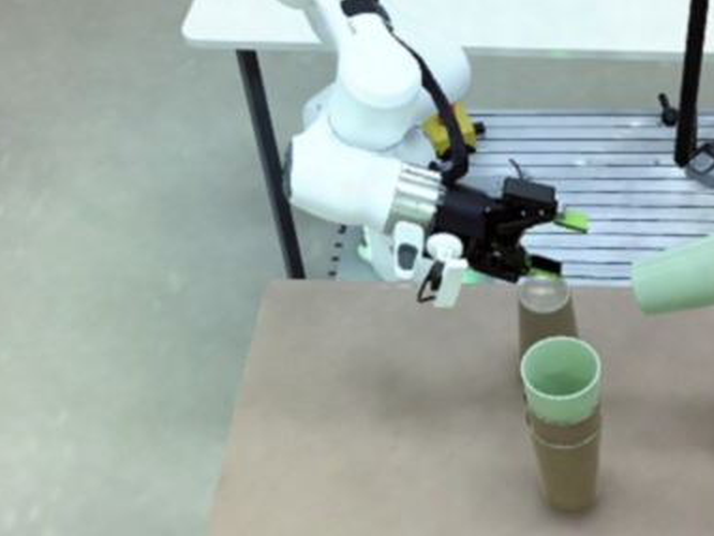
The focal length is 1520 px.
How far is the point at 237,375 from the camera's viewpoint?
328.6cm

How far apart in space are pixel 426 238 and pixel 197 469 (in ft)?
4.97

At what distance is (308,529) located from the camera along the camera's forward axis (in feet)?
6.37

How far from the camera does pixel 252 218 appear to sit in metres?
3.60

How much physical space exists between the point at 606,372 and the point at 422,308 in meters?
0.28

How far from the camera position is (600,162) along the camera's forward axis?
2.49 metres

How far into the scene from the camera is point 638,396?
2004 mm

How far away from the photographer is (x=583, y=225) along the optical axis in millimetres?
1731

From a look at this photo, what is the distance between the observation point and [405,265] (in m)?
1.74

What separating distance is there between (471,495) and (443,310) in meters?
0.31

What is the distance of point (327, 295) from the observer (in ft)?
7.23

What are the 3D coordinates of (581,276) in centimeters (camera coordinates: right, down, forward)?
(34.5, 1.3, 233.8)

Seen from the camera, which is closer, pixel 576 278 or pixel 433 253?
pixel 433 253

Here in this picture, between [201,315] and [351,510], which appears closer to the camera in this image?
[351,510]

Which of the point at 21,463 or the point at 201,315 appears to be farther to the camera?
the point at 201,315

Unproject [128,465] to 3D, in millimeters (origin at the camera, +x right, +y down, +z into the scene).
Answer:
(-478, 413, 3168)

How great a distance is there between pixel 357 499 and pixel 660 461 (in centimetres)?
38.8
